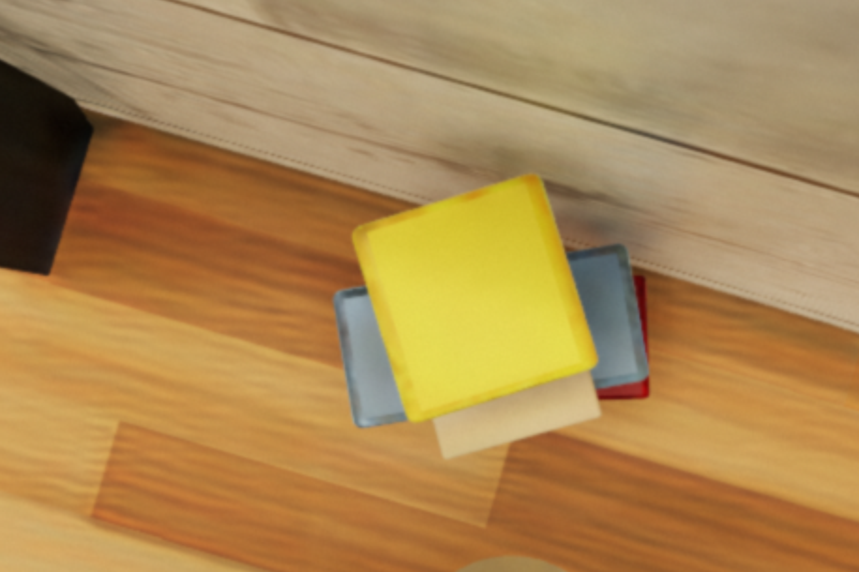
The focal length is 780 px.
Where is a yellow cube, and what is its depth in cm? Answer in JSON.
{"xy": [481, 284], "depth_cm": 11.1}
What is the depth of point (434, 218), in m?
0.11
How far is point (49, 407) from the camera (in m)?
0.21
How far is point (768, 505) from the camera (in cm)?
21.2
